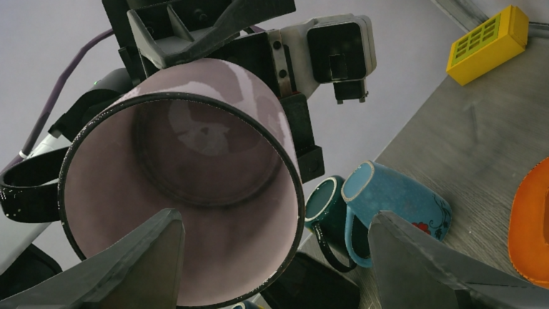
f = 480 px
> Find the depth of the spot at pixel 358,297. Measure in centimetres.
57 centimetres
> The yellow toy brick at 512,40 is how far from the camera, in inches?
23 inches
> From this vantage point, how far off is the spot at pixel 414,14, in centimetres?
78 centimetres
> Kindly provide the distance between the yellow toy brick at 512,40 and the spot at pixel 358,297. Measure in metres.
0.37 metres
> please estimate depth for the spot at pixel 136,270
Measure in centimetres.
10 centimetres
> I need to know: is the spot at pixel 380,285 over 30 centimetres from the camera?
no
